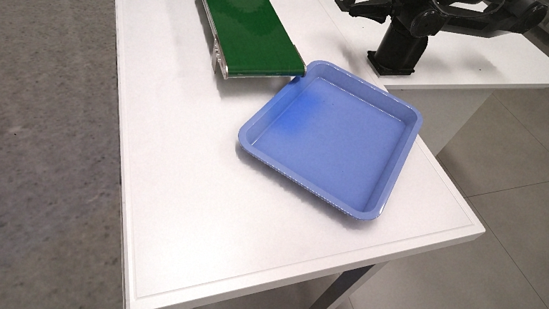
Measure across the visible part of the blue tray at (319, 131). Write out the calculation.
Real size ≈ 25.2 cm
Edges: (268, 101), (400, 171)
Size in pixels = √((400 - 268)² + (171 - 101)²) = 149 px
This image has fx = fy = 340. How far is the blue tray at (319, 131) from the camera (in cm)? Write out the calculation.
Distance from the camera = focal length × real size / size in pixels = 340 × 25.2 / 149 = 57.5 cm
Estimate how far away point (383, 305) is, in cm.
121.5
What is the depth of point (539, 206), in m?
1.704
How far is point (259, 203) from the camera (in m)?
0.502
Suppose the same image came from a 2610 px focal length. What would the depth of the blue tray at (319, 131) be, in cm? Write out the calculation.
Distance from the camera = focal length × real size / size in pixels = 2610 × 25.2 / 149 = 441.4 cm
